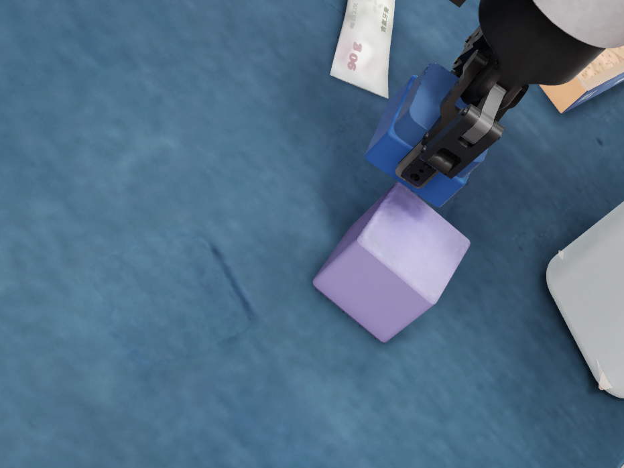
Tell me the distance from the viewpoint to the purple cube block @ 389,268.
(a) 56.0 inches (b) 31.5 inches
b
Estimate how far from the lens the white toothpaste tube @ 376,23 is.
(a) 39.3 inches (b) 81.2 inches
a
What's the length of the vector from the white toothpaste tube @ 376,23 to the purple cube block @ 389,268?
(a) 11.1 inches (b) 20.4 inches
a
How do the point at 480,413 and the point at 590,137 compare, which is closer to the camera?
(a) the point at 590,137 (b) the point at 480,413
b
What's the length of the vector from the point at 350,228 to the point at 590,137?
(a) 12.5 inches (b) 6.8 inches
a
